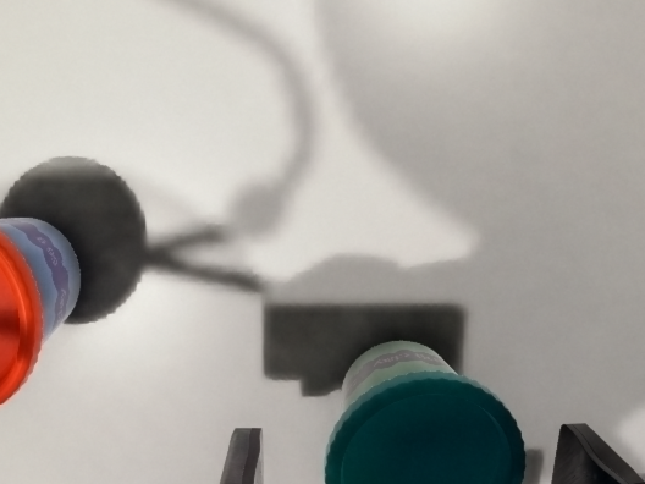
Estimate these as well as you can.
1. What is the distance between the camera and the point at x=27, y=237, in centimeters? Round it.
Roughly 16 cm
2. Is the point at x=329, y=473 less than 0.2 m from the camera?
Yes
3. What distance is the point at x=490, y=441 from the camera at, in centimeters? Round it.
Roughly 15 cm
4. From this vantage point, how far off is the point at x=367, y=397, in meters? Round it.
Roughly 0.15 m
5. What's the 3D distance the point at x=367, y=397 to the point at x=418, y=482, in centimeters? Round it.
Roughly 3 cm
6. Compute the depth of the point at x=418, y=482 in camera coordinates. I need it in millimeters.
Roughly 155 mm
